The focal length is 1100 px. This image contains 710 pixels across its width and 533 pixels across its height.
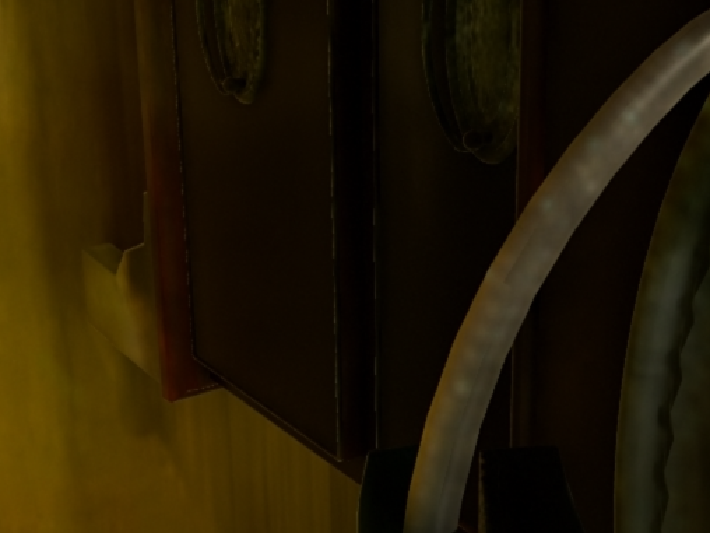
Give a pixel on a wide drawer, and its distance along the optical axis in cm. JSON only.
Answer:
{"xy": [273, 148], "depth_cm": 57.0}

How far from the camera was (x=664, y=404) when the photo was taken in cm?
10.7

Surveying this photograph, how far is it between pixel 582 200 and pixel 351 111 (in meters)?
0.452

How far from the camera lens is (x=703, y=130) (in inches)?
3.69

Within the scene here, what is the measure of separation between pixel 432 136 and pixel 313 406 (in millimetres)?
181

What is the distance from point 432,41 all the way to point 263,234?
0.175 m

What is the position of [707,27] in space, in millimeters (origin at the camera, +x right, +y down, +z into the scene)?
(23, -15, 70)

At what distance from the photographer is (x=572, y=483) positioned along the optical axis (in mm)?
122

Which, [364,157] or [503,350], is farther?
[364,157]

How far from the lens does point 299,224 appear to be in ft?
1.846

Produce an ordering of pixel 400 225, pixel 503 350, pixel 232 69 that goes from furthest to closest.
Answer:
pixel 232 69, pixel 400 225, pixel 503 350

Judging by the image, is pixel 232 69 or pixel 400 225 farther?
pixel 232 69

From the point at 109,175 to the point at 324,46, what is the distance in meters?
0.367

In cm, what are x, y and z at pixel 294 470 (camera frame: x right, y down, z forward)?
(-5.5, 18.5, 101.5)

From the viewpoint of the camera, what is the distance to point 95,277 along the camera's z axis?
0.823 meters

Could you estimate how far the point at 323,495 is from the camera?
1.044m

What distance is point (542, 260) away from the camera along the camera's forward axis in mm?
74

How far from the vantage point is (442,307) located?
1.624 feet
